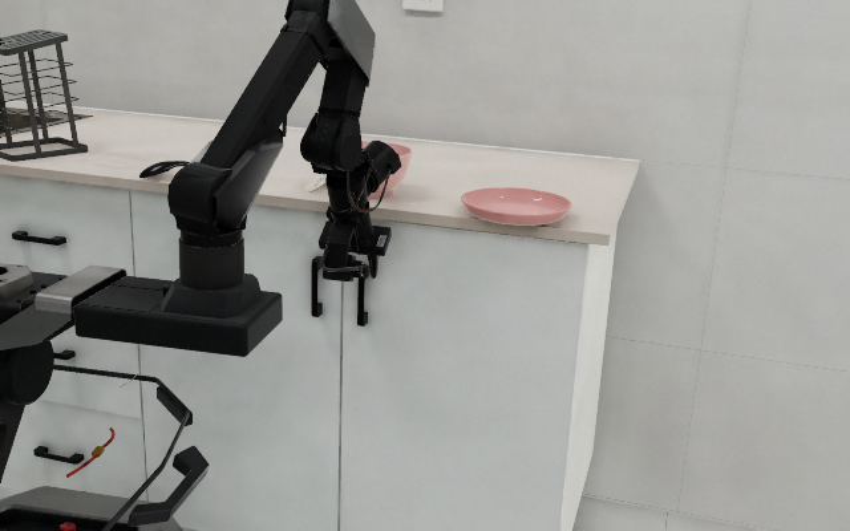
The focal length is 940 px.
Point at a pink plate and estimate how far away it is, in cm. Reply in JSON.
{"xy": [509, 199], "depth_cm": 152.8}
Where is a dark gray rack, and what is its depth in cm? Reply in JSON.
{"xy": [21, 40], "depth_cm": 168.3}
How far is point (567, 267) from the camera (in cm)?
142.7
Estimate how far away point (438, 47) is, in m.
1.975
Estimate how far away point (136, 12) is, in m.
2.156
